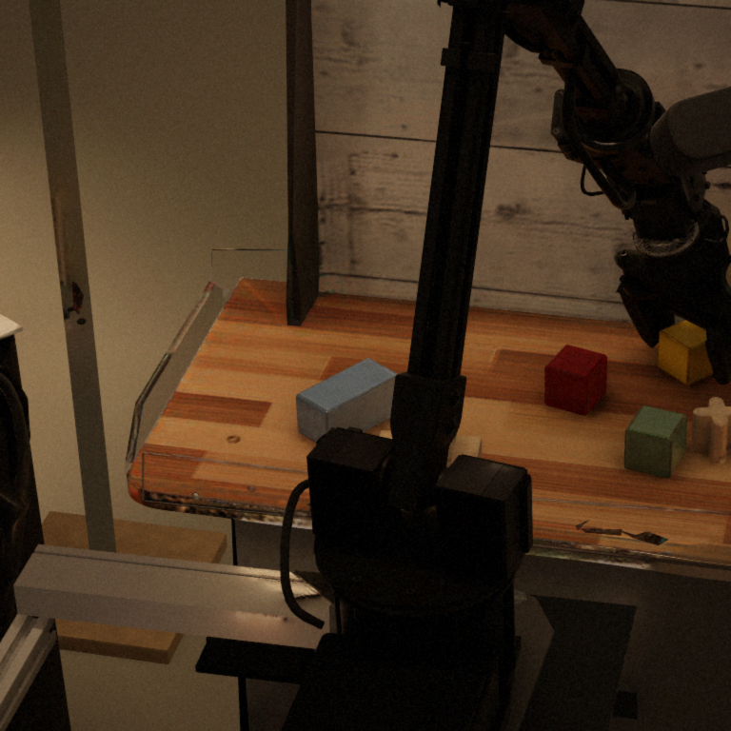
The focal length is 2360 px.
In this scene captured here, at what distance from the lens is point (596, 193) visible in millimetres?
1391

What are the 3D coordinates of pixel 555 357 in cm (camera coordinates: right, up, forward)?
(11.8, 0.5, 146.6)

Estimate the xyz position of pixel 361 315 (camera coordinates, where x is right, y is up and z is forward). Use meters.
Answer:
(-0.003, 0.033, 1.573)

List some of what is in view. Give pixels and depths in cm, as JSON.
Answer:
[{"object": "green cube", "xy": [645, 434], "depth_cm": 139.3}, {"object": "wooden cross-shaped block", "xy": [711, 441], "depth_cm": 141.3}, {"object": "red cube", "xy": [582, 379], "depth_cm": 144.8}]

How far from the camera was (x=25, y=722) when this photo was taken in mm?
1726

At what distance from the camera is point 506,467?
113.5 cm

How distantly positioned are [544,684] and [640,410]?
0.257 m

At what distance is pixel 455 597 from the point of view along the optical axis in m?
1.126

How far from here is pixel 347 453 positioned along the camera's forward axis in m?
1.153

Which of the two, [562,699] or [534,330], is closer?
[562,699]

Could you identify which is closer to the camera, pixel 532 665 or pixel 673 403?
pixel 532 665

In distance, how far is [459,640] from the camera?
3.774 feet

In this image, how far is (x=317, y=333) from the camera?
1555mm

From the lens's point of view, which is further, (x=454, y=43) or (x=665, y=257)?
(x=665, y=257)

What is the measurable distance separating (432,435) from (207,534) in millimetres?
1144

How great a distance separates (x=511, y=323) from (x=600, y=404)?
11.1cm

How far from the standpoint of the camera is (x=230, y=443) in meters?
1.450

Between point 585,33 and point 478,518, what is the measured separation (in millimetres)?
268
